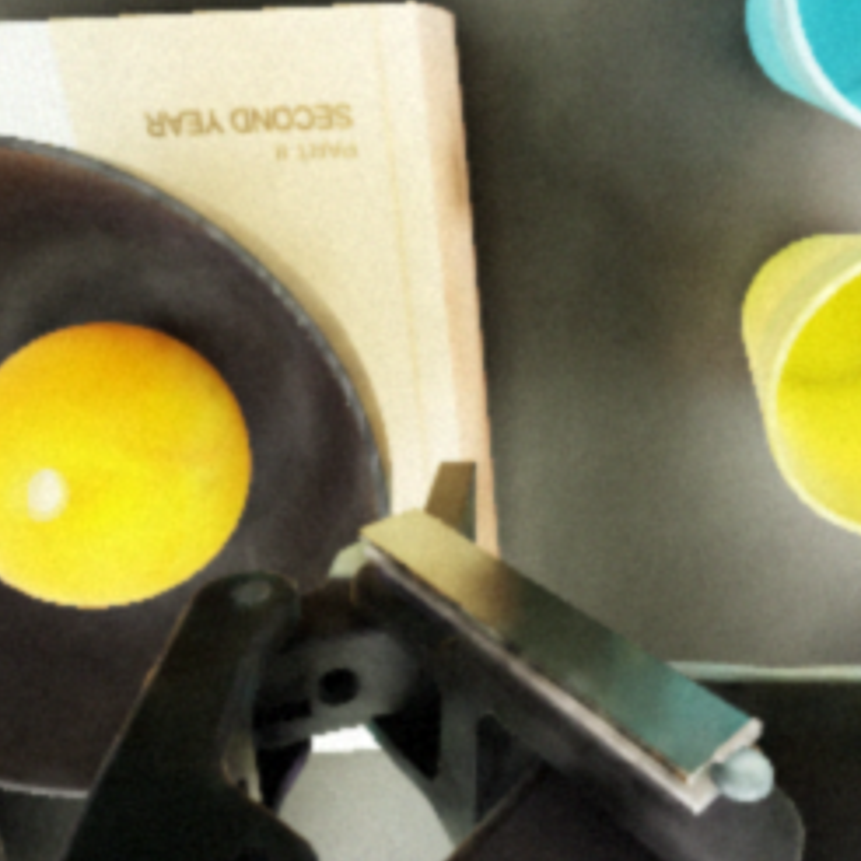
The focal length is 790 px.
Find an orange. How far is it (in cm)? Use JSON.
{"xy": [71, 484], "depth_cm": 18.6}
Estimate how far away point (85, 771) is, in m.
0.215
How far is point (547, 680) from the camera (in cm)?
8.2
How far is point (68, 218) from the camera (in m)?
0.212
